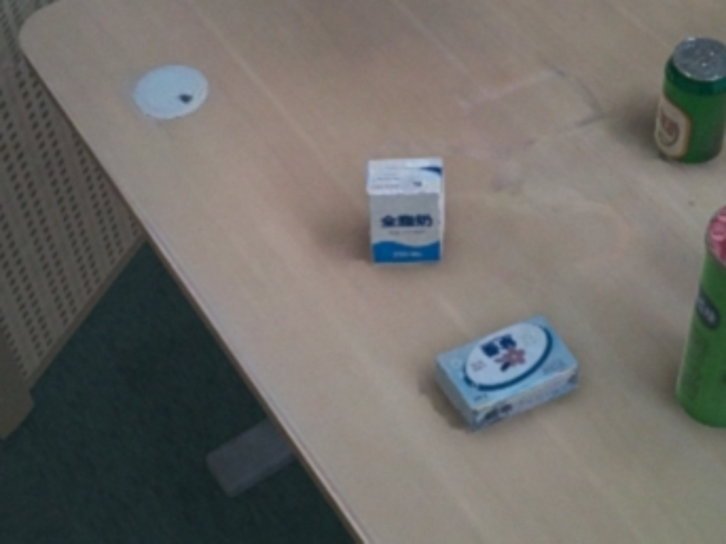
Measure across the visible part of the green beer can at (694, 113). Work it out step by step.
Actual size ~ 12.2 cm
Edges: (686, 164), (707, 38)
Apparent size = sqrt((707 - 686)**2 + (164 - 38)**2) = 128 px
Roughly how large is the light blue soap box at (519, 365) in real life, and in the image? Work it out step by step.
Actual size ~ 10.4 cm
Edges: (448, 396), (564, 347)
Apparent size = sqrt((564 - 448)**2 + (396 - 347)**2) = 126 px
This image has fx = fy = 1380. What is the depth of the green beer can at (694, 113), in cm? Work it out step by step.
Depth = focal length * actual size / apparent size = 1380 * 12.2 / 128 = 131.5 cm
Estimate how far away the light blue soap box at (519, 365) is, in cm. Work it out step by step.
Depth = focal length * actual size / apparent size = 1380 * 10.4 / 126 = 113.9 cm
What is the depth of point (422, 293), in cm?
123.4
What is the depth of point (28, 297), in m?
1.952
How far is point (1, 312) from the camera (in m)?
1.901
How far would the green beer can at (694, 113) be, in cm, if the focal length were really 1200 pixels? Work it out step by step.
Depth = focal length * actual size / apparent size = 1200 * 12.2 / 128 = 114.4 cm
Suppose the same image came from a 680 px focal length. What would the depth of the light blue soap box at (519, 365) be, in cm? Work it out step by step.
Depth = focal length * actual size / apparent size = 680 * 10.4 / 126 = 56.1 cm
